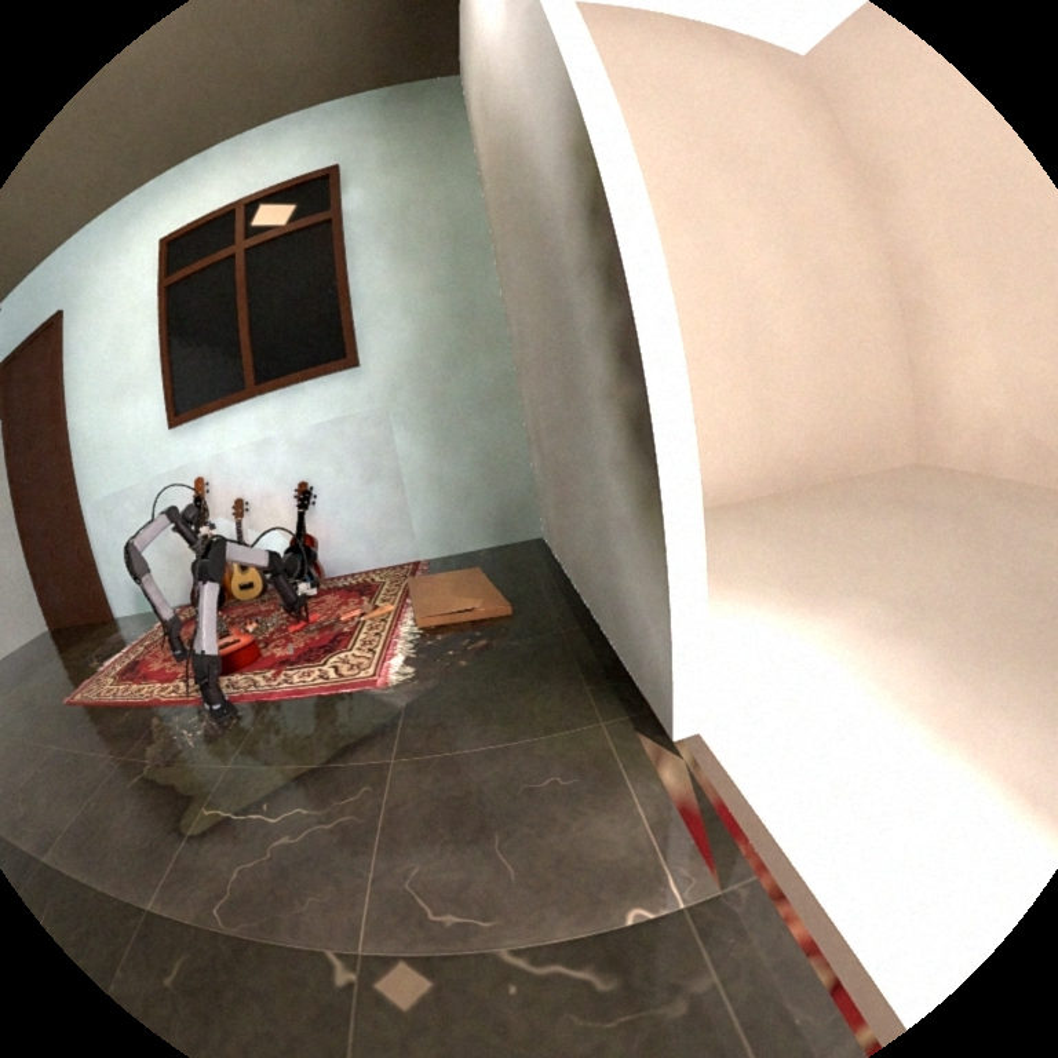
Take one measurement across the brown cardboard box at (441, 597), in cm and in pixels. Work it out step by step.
Real size ≈ 29.8 cm
Edges: (410, 602), (497, 590)
Size in pixels = √((497 - 410)² + (602 - 590)²) = 88 px
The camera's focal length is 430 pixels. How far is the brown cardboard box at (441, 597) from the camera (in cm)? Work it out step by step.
Depth = focal length · real size / size in pixels = 430 · 29.8 / 88 = 145.6 cm
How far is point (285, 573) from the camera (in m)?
1.27
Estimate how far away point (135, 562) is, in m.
1.09
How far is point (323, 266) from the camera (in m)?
1.65
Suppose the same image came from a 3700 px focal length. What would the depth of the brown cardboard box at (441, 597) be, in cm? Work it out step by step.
Depth = focal length · real size / size in pixels = 3700 · 29.8 / 88 = 1253.0 cm
